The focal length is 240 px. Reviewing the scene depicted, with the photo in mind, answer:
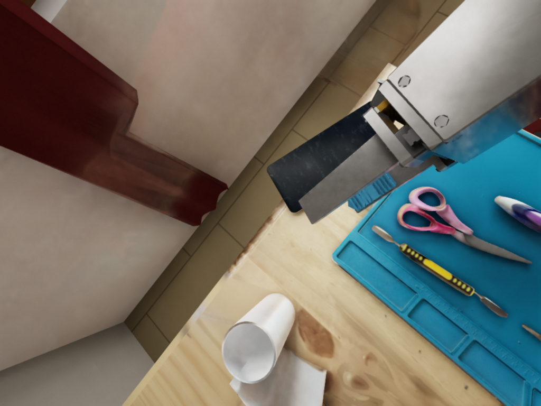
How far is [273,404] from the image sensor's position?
0.211m

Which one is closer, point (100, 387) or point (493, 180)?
point (493, 180)

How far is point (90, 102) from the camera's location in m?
0.495

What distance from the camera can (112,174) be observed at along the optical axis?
0.642m

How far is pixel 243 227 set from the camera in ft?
3.943

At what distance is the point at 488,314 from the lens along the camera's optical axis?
0.246 metres

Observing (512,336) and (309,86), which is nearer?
(512,336)

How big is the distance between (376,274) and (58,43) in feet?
1.924

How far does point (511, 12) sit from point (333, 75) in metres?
1.270

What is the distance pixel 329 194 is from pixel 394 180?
0.089 m

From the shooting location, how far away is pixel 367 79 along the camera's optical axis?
3.806 feet

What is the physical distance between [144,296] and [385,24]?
6.069ft

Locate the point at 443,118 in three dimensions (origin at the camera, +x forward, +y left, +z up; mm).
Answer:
(107, -77, 37)

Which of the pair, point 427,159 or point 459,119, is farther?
point 427,159

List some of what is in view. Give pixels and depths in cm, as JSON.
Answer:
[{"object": "pink scissors", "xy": [448, 213], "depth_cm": 26.1}, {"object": "purple toothbrush", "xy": [516, 207], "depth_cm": 24.3}, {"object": "white paper tube", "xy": [258, 341], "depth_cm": 25.9}]

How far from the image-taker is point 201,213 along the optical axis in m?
1.164

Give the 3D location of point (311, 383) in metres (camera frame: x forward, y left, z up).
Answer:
(0.254, -0.043, -0.191)

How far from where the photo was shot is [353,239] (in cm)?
28.6
